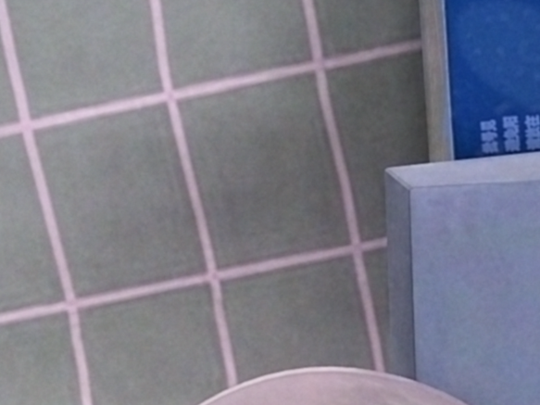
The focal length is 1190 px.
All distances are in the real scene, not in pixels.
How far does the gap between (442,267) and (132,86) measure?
0.498 ft

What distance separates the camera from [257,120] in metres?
0.32

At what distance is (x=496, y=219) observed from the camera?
0.19 m

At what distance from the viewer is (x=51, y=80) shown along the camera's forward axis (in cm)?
32.0

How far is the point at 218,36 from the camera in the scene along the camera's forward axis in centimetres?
31.7

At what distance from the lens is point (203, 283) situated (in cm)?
32.2

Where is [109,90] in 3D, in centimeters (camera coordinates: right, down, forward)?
(-4.2, -3.0, 31.9)

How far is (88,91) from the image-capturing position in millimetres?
320

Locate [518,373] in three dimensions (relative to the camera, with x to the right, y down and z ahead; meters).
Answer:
(0.040, 0.027, 0.188)

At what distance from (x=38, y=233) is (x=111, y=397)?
4.9 cm

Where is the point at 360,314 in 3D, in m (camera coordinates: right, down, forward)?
(0.025, 0.030, 0.321)

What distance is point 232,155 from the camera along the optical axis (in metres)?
0.32

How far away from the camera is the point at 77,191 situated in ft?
1.05

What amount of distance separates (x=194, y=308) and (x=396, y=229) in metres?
0.11

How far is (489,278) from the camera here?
0.614ft
